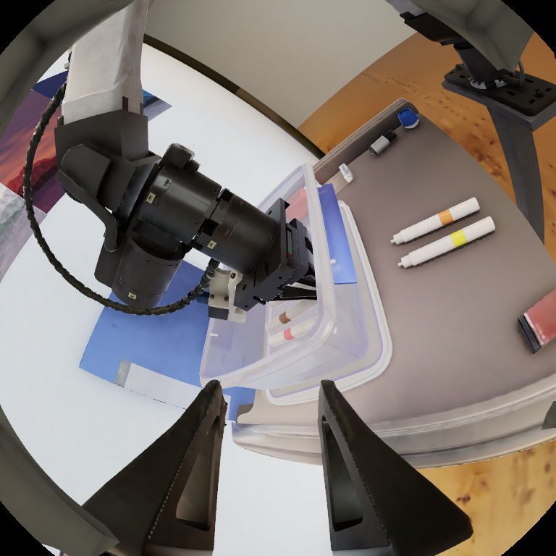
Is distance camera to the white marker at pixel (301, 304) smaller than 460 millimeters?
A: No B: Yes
B
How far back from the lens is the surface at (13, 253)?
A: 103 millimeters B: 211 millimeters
B
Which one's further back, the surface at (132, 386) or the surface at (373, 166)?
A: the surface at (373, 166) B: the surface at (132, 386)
A
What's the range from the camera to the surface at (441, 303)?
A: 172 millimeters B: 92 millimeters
A
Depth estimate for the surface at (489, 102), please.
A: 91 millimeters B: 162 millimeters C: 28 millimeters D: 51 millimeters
B
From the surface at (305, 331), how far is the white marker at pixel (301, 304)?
34 millimeters
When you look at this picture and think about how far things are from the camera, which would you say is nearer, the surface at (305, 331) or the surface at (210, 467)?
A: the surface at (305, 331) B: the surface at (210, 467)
B
